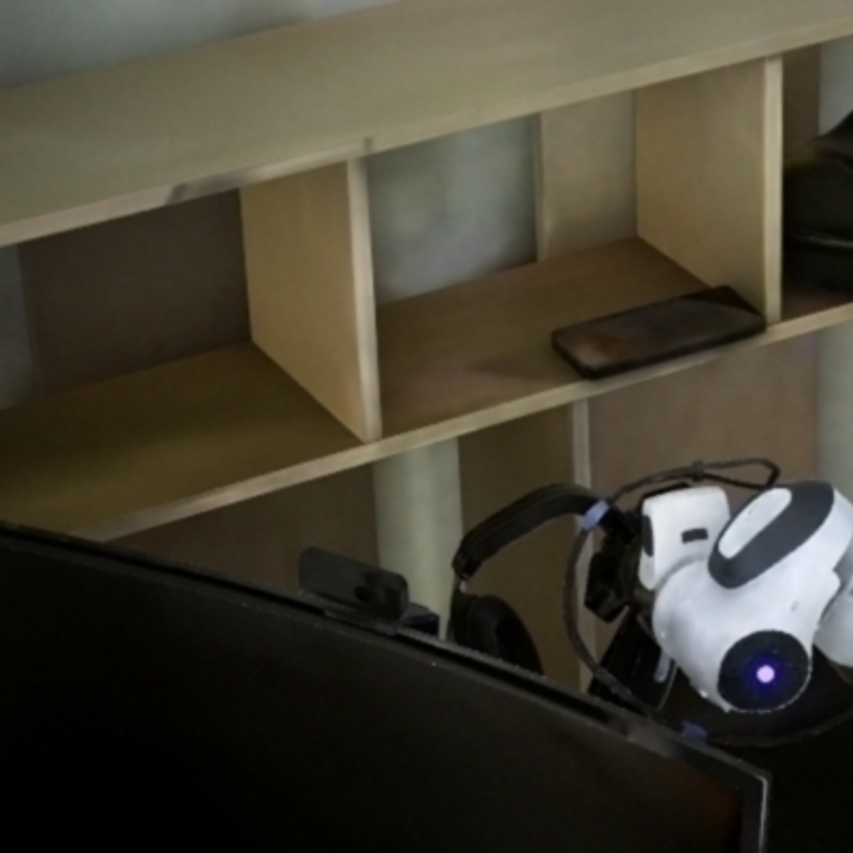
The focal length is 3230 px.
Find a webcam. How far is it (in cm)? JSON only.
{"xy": [316, 576], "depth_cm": 234.0}
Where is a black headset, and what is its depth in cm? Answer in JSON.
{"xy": [476, 630], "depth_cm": 265.3}
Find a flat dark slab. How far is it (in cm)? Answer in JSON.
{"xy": [628, 340], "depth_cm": 280.9}
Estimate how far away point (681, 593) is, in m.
2.449
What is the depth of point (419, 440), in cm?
271.1
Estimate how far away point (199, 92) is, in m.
2.639
